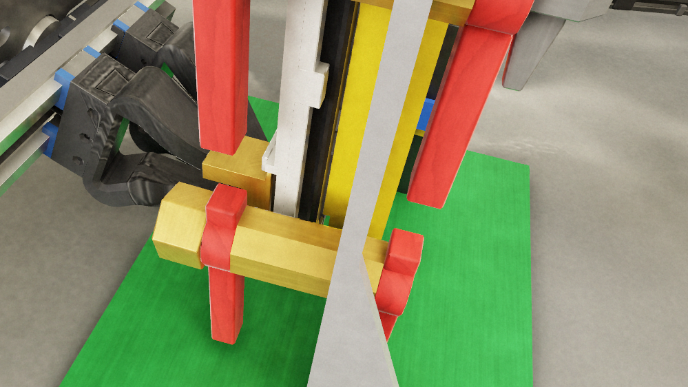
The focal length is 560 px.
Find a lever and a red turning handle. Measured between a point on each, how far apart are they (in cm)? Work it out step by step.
Lever: pixel (487, 24), depth ≈ 9.6 cm
Red turning handle: pixel (408, 245), depth ≈ 15.0 cm
Offset across the image ≈ 3.7 cm
Depth offset = 15.0 - 9.6 = 5.4 cm
Distance = √(offset across the image² + depth offset²) = √(3.7² + 5.4²) = 6.5 cm
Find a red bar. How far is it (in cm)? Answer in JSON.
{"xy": [225, 118], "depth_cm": 12.6}
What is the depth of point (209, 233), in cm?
15.6
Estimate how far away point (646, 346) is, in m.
0.250
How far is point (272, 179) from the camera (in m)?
0.167
